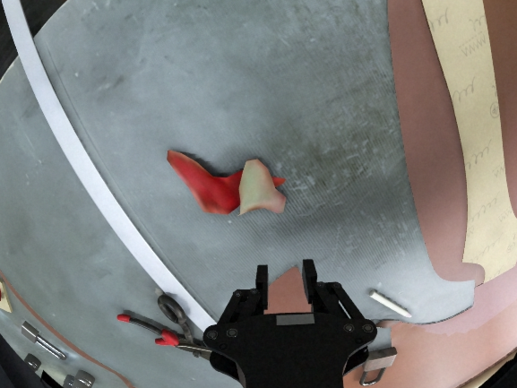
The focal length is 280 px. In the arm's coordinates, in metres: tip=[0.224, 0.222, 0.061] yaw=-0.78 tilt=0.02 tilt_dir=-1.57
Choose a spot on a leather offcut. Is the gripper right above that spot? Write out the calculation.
Leather offcut: pixel (261, 179)
Where the gripper would land: (280, 226)
Error right in the picture ≈ -0.015 m
Error up in the picture ≈ 0.051 m
Picture right, in the arm's axes = (cos(yaw), sin(yaw)) = (cos(-0.78), sin(-0.78)) = (0.711, -0.703)
Picture up, in the arm's axes = (-sin(yaw), cos(yaw)) = (0.703, 0.711)
Move = error right · picture right + error up · picture up = -0.015 · (0.711, -0.703) + 0.051 · (0.703, 0.711) = (0.025, 0.047) m
Target = tip + move = (0.224, 0.222) + (0.025, 0.047) = (0.249, 0.269) m
Distance to move = √(0.025² + 0.047²) = 0.053 m
Lined up (within 0.02 m)? 0.053 ≥ 0.02, so no
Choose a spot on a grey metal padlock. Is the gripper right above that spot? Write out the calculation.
Grey metal padlock: pixel (390, 353)
Where the gripper would land: (280, 226)
Error right in the picture ≈ 0.155 m
Error up in the picture ≈ -0.229 m
Picture right, in the arm's axes = (cos(yaw), sin(yaw)) = (cos(-0.78), sin(-0.78)) = (0.711, -0.703)
Picture up, in the arm's axes = (-sin(yaw), cos(yaw)) = (0.703, 0.711)
Move = error right · picture right + error up · picture up = 0.155 · (0.711, -0.703) + (-0.229) · (0.703, 0.711) = (-0.051, -0.272) m
Target = tip + move = (0.224, 0.222) + (-0.051, -0.272) = (0.173, -0.050) m
Distance to move = √((-0.051)² + (-0.272)²) = 0.277 m
Lined up (within 0.02 m)? 0.277 ≥ 0.02, so no
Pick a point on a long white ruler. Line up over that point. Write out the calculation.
Long white ruler: pixel (92, 175)
Where the gripper would land: (280, 226)
Error right in the picture ≈ -0.177 m
Error up in the picture ≈ 0.057 m
Picture right, in the arm's axes = (cos(yaw), sin(yaw)) = (cos(-0.78), sin(-0.78)) = (0.711, -0.703)
Picture up, in the arm's axes = (-sin(yaw), cos(yaw)) = (0.703, 0.711)
Move = error right · picture right + error up · picture up = -0.177 · (0.711, -0.703) + 0.057 · (0.703, 0.711) = (-0.086, 0.165) m
Target = tip + move = (0.224, 0.222) + (-0.086, 0.165) = (0.138, 0.387) m
Distance to move = √((-0.086)² + 0.165²) = 0.186 m
Lined up before moving (within 0.02 m)? 0.186 ≥ 0.02, so no
